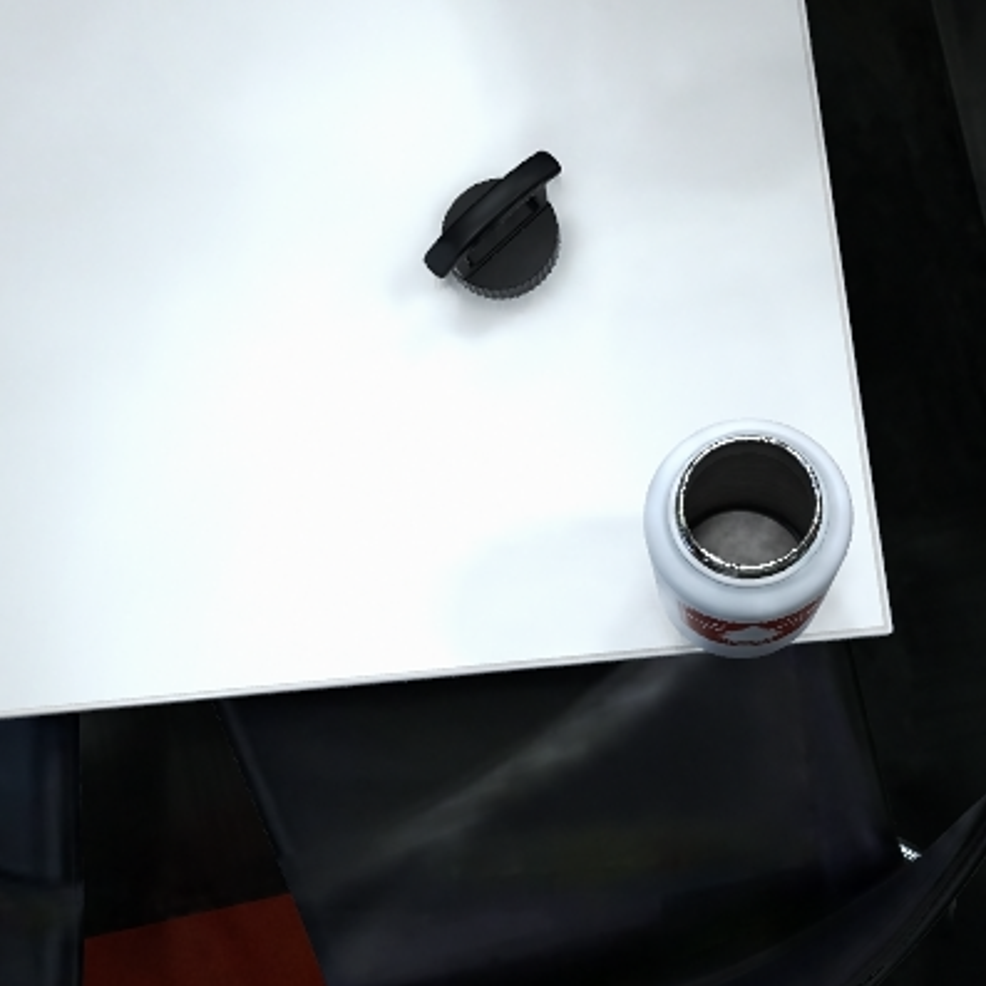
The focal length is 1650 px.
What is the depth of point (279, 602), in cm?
98.1
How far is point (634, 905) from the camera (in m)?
1.154
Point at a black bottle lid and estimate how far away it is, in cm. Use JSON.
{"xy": [512, 209], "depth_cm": 92.2}
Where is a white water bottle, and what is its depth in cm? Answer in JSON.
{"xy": [781, 527], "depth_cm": 90.8}
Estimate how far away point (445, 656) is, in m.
0.952
